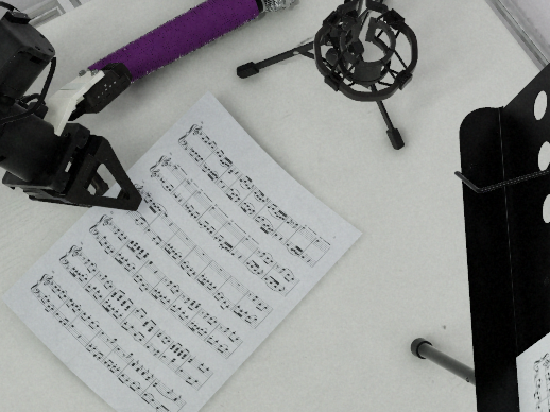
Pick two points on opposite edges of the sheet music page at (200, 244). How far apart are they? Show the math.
Physical span ≈ 29.5 cm
Opposite edges: (78, 376), (277, 163)
Span in the image = √((277 − 78)² + (376 − 163)²) = 291 px
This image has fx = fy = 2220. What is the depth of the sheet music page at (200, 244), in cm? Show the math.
Depth = focal length × physical span ÷ span in the image = 2220 × 29.5 ÷ 291 = 225.1 cm
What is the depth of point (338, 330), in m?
2.14
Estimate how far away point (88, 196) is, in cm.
203.6
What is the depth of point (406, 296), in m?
2.16
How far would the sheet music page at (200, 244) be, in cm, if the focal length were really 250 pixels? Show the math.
Depth = focal length × physical span ÷ span in the image = 250 × 29.5 ÷ 291 = 25.3 cm
